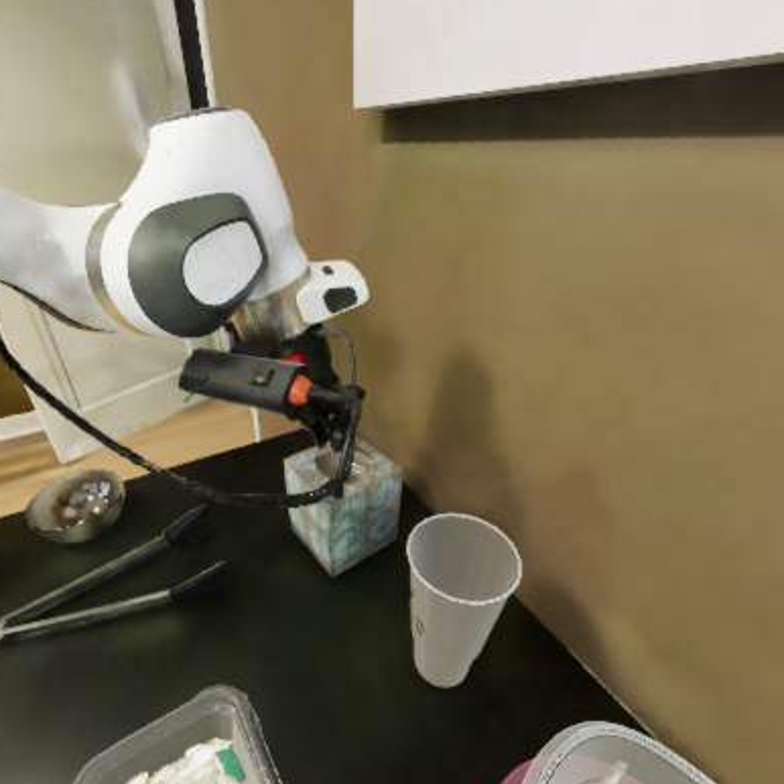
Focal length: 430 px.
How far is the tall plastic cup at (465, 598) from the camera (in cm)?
40.7
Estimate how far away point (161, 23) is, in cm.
157.1
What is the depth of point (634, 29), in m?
0.255
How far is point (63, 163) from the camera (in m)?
1.515
